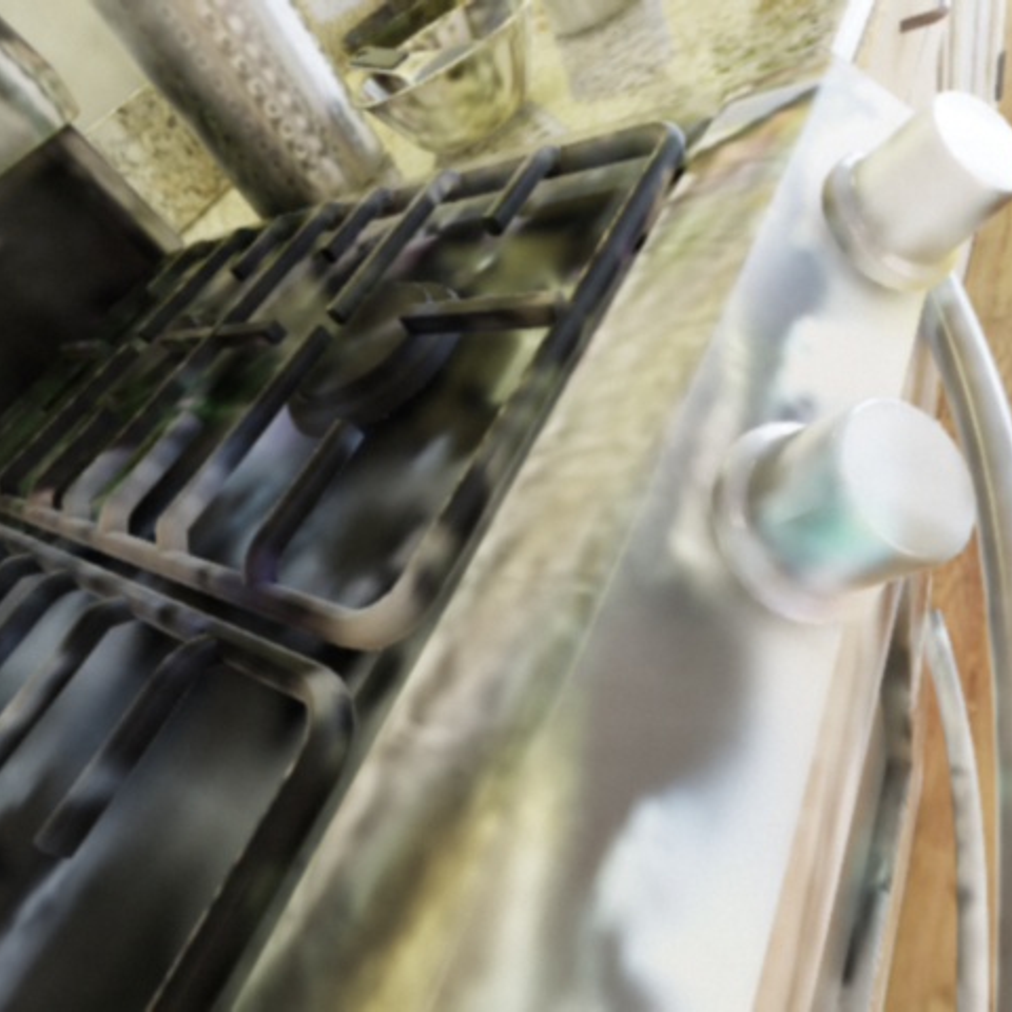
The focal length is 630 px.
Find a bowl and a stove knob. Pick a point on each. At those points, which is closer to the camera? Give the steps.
Bowl: pixel (475, 112), depth ~ 39.0 cm
Stove knob: pixel (943, 184), depth ~ 16.9 cm
Depths: 16.9 < 39.0
Answer: stove knob
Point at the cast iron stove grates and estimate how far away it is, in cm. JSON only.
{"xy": [203, 652], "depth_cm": 17.8}
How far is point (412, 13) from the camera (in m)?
0.646
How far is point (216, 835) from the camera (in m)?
0.166
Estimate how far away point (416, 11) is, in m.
0.646
